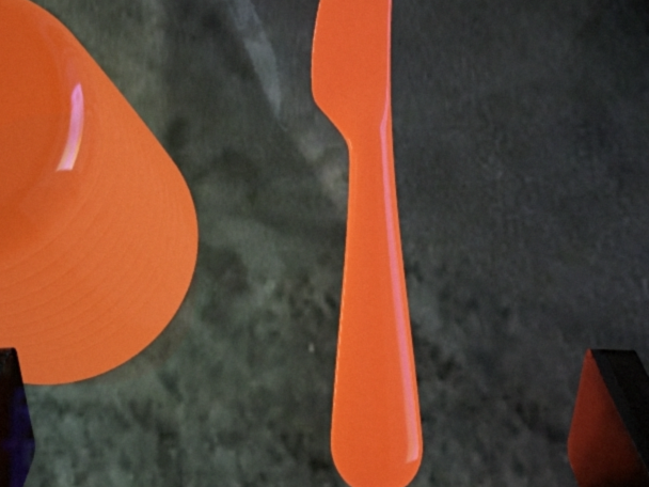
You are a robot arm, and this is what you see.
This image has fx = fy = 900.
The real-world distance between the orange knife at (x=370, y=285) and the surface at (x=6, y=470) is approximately 11.8 centimetres.
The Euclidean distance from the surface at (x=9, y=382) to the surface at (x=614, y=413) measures 8.5 centimetres.
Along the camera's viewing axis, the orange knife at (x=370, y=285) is 22.9 centimetres out.
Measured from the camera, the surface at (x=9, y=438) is 12.9 centimetres away.
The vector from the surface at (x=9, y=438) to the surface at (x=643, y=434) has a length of 8.8 centimetres.
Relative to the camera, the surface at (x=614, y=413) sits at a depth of 12.2 centimetres.
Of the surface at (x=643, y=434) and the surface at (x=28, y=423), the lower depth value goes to the surface at (x=643, y=434).
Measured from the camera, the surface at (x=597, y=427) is 13.0 centimetres away.
